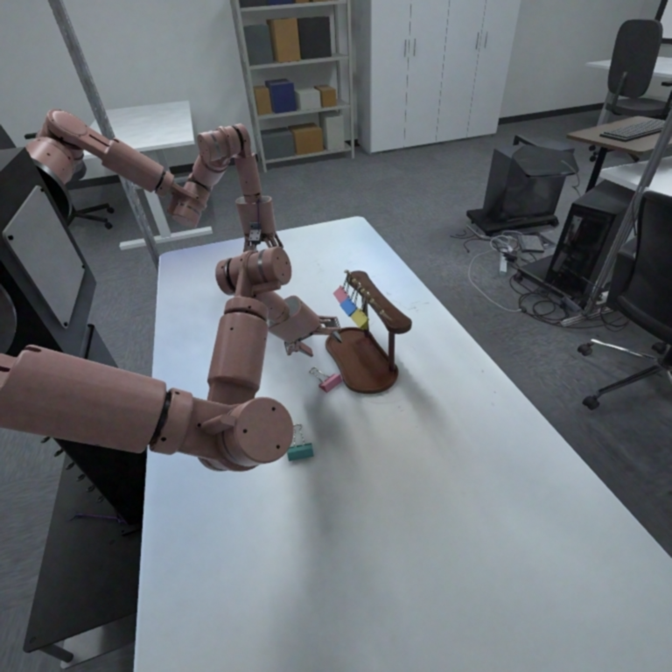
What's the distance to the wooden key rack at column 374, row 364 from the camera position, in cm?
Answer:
96.7
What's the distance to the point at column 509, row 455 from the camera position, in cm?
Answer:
76.5
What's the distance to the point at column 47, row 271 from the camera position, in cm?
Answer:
64.2
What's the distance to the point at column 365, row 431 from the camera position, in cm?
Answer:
82.5
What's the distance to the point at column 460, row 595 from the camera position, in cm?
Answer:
59.4
